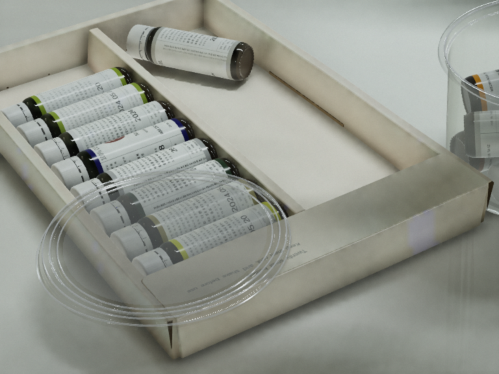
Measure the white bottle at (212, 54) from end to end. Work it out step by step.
True size ~ 6.8 cm
Edges: (146, 42), (253, 63)
Apparent size = sqrt((253 - 146)**2 + (63 - 42)**2) = 109 px
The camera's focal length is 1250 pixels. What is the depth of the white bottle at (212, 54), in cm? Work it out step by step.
Distance from the camera = focal length * true size / apparent size = 1250 * 6.8 / 109 = 78.0 cm
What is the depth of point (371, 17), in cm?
82.9
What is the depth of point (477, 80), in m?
0.646
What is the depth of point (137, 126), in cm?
68.8
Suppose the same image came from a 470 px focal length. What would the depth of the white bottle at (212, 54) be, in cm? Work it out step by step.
Distance from the camera = focal length * true size / apparent size = 470 * 6.8 / 109 = 29.3 cm
